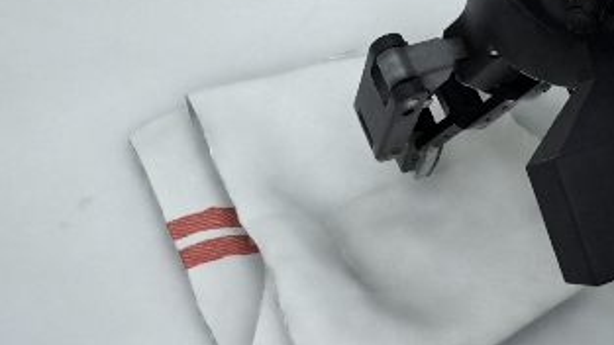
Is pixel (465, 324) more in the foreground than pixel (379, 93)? No
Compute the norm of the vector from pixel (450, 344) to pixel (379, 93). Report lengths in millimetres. 116
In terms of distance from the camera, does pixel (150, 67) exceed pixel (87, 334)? Yes
